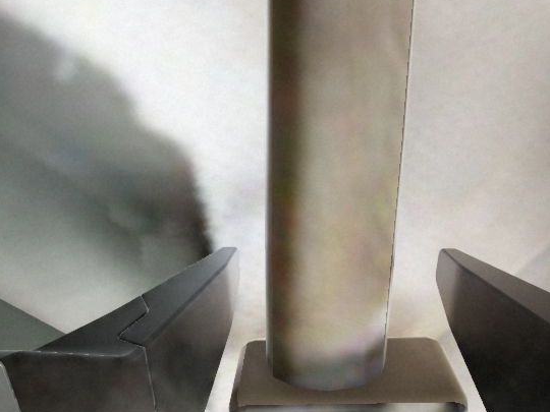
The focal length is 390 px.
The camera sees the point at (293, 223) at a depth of 3 in.
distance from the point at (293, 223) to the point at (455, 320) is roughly 2 in
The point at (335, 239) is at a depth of 3 in.
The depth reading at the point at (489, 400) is 3 in.
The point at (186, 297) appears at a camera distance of 3 in.
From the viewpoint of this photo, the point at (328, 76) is 3 in away.
